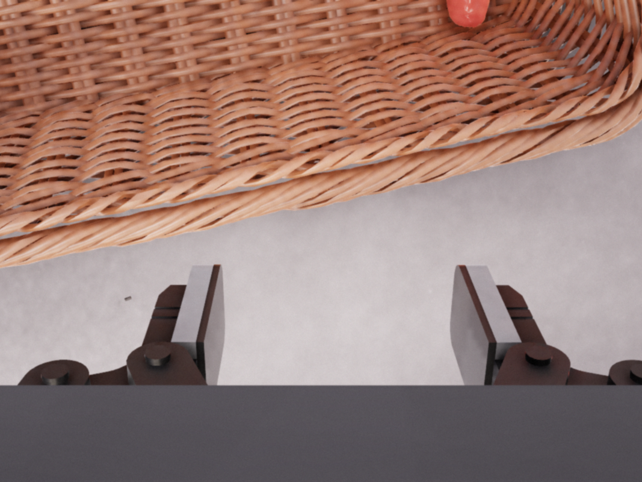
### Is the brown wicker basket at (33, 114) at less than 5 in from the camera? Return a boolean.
false

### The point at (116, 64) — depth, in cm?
roughly 28.9 cm

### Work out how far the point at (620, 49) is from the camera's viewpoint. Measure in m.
roughly 0.278 m

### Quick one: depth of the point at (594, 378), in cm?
roughly 16.6 cm

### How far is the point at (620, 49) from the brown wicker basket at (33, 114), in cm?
roughly 19.8 cm

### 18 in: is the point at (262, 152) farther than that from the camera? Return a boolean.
false

